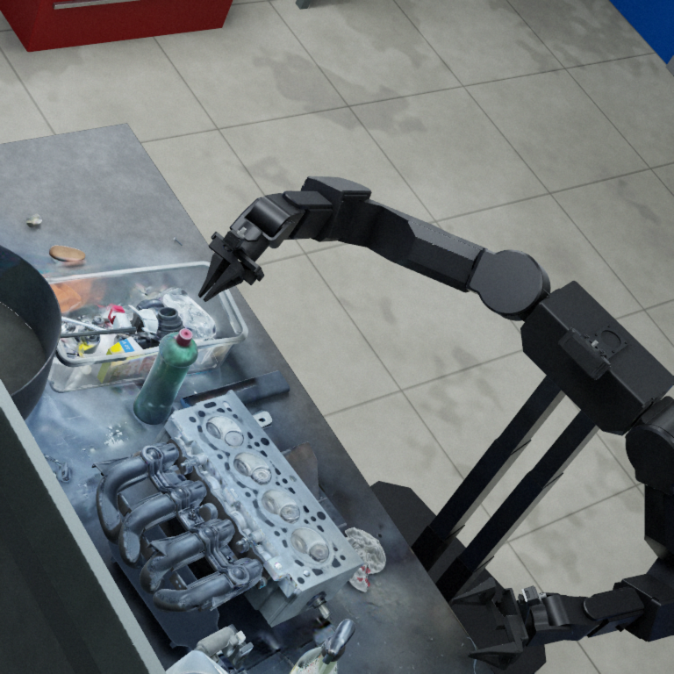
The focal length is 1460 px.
Between the green bottle at (174, 369) and the spot at (98, 619), the one that lies farther from the camera is the green bottle at (174, 369).
The spot at (254, 433) lies at roughly 2.58 meters from the camera.
Looking at the spot at (412, 412) and the spot at (497, 530), what sits nearer the lens is the spot at (497, 530).
Along the camera's viewing axis, the spot at (89, 336) is 2.75 meters out.
Looking through the camera, the spot at (119, 273) is about 2.77 meters away.
Straight-line distance, the spot at (497, 530) to the spot at (119, 273): 0.96 meters.
From the lens, the spot at (48, 355) is about 2.59 meters away.
